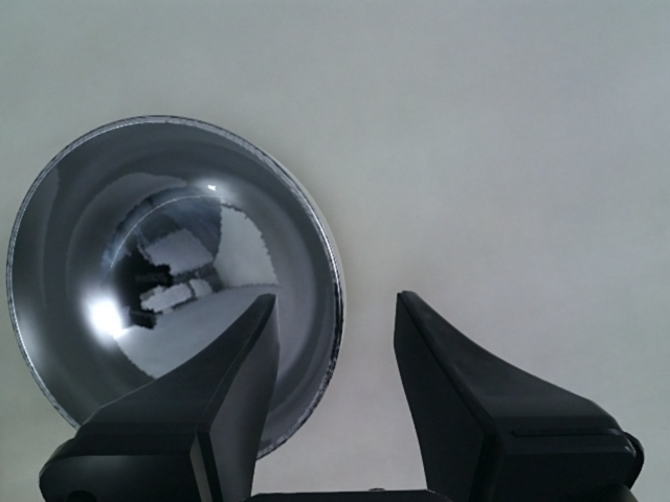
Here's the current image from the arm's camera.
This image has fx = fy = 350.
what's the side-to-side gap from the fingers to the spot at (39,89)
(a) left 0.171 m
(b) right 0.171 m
(a) left 0.171 m
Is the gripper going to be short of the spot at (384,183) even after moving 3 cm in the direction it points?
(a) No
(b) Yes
(b) Yes
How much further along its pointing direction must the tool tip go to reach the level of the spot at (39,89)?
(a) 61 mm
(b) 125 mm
(b) 125 mm
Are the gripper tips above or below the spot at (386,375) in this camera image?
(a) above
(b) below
(a) above
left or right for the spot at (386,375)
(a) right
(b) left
(a) right
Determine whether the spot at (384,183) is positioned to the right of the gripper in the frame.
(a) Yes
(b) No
(a) Yes
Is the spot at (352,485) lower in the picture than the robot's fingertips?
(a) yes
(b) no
(a) yes
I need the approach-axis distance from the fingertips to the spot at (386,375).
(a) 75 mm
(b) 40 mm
(b) 40 mm
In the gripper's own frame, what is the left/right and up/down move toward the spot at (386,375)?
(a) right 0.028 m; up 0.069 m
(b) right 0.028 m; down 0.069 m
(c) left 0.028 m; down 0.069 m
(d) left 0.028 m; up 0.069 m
(b) right 0.028 m; down 0.069 m
